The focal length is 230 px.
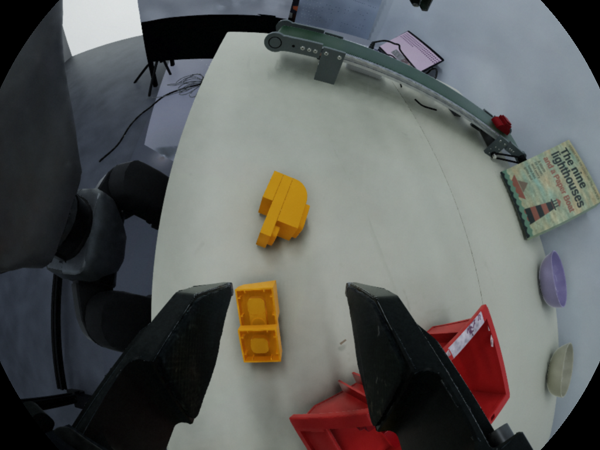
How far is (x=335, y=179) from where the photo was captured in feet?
0.844

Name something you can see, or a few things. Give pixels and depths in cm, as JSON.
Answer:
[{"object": "green conveyor belt", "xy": [317, 44], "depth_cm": 28.4}, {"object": "purple bowl", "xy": [549, 282], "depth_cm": 24.6}, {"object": "book", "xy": [531, 181], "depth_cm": 31.9}, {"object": "orange block", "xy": [259, 319], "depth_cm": 15.8}]

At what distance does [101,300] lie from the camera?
21.5 cm

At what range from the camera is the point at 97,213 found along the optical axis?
0.220 metres

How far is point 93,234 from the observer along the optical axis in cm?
20.9

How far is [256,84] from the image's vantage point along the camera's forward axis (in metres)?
0.309

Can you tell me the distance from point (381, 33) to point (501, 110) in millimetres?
989

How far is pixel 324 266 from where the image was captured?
0.693 feet

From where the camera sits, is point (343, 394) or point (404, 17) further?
point (404, 17)

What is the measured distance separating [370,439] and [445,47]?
116.4 centimetres

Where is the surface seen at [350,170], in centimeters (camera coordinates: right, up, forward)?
(6.1, 6.6, 26.8)

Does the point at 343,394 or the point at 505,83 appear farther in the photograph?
the point at 505,83

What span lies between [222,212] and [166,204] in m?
0.061

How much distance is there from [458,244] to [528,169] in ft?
1.179

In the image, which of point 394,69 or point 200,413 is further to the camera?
point 394,69

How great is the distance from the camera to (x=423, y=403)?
0.031 m

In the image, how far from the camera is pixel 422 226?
0.848 feet

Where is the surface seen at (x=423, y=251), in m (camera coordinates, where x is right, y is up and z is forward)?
(0.148, -0.032, 0.243)
